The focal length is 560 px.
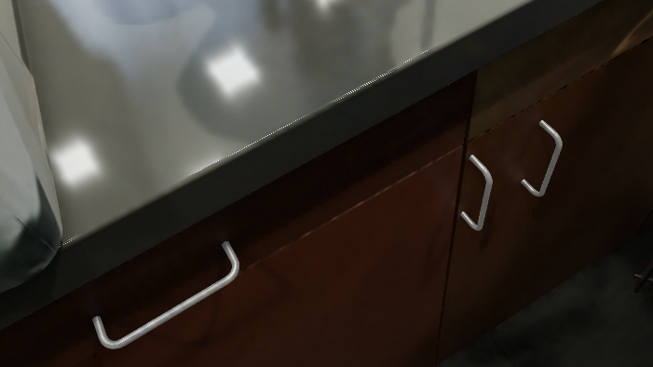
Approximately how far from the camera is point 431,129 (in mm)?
444

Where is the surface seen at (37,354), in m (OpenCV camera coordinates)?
(-0.198, 0.117, 0.383)

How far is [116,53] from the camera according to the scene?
377mm

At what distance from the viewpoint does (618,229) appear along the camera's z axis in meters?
1.034

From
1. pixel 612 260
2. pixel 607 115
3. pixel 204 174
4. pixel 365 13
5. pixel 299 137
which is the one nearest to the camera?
pixel 204 174

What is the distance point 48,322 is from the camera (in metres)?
0.365

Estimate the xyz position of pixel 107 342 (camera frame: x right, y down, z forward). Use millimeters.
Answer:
(-145, 105, 370)

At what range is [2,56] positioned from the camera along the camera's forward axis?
31.2cm

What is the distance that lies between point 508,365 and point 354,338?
55.2 cm

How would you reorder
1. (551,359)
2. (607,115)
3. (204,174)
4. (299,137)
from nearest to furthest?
(204,174) → (299,137) → (607,115) → (551,359)

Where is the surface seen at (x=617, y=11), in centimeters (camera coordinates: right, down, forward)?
(24.0, -14.2, 46.5)

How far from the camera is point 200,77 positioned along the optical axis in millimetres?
354

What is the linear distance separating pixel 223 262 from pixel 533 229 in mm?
496

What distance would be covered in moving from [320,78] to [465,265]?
45.3 centimetres

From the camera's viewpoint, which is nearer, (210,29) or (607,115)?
(210,29)

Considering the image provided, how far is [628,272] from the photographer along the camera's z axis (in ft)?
3.901

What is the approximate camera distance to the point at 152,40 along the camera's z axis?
38.0cm

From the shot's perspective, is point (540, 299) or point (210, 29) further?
point (540, 299)

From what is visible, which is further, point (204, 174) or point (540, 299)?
point (540, 299)

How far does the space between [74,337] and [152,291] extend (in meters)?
0.061

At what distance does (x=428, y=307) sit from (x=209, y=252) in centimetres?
44.2

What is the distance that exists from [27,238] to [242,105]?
13.7 centimetres

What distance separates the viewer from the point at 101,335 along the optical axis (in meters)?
0.373
